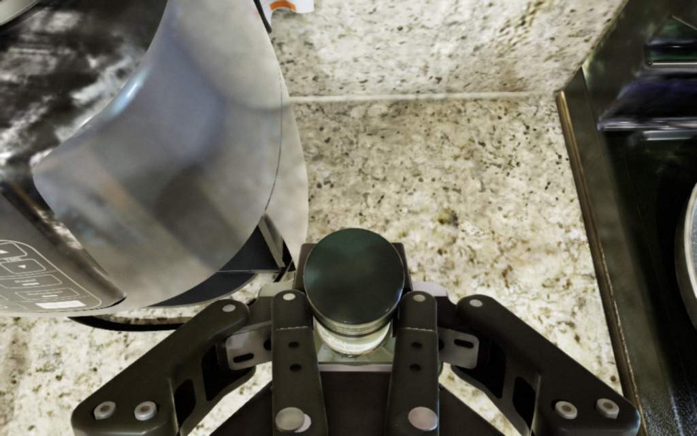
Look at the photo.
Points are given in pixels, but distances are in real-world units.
distance from pixel (627, 331) to pixel (484, 260) ... 139 millimeters.
pixel (209, 424) z distance from camera ... 429 millimeters.
greater camera distance (pixel (593, 429), pixel (139, 60)) ... Pixel (139, 60).
pixel (627, 331) observed depth ... 440 millimeters.
dist pixel (525, 187) to pixel (139, 60) ... 425 millimeters.
pixel (525, 187) z-depth ... 518 millimeters.
